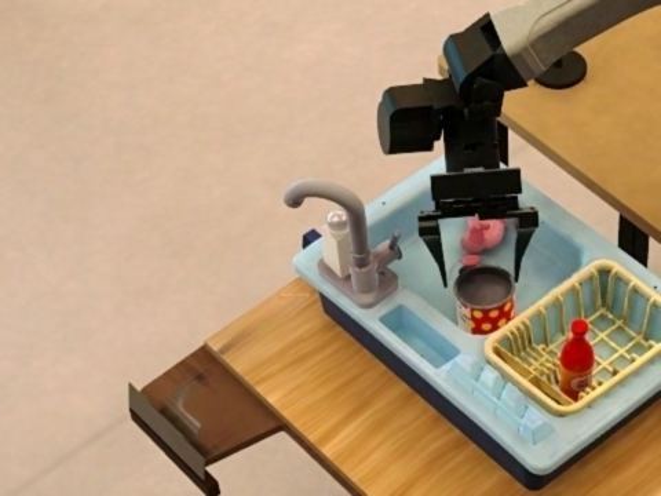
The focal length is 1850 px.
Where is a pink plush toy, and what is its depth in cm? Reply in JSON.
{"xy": [477, 240], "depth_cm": 206.9}
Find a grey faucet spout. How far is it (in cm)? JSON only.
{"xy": [342, 197], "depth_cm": 188.8}
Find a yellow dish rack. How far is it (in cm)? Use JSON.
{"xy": [529, 386], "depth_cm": 187.7}
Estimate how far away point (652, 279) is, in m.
1.962
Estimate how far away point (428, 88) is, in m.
1.912
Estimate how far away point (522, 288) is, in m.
2.047
